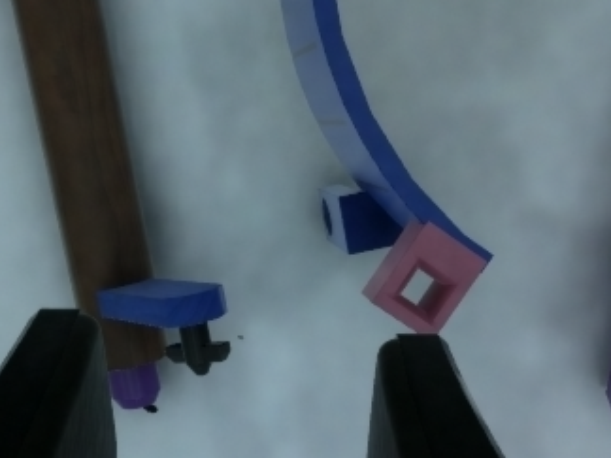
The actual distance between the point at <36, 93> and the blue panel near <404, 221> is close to 11.9 cm.
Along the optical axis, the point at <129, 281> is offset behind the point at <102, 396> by 20.3 cm.
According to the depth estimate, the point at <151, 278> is 30.9 cm from the camera.
